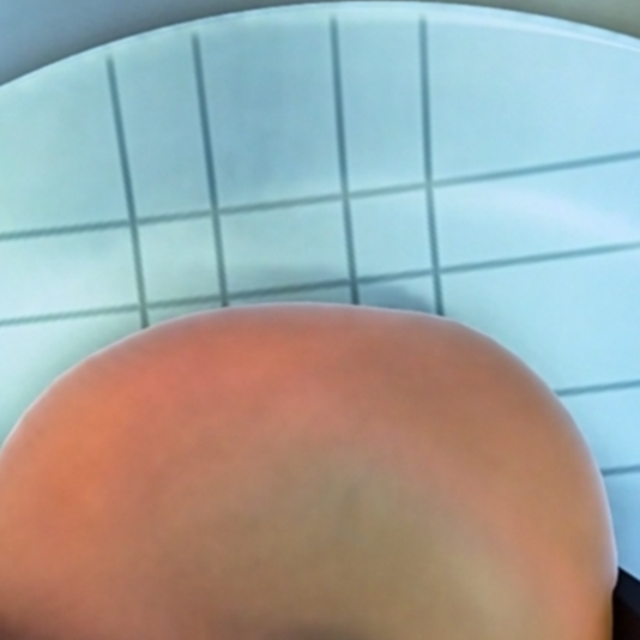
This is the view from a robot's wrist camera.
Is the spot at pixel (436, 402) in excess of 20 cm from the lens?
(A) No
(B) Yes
A

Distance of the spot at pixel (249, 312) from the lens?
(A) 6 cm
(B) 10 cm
B

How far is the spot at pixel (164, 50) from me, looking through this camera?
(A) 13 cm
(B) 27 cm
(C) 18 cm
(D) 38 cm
A

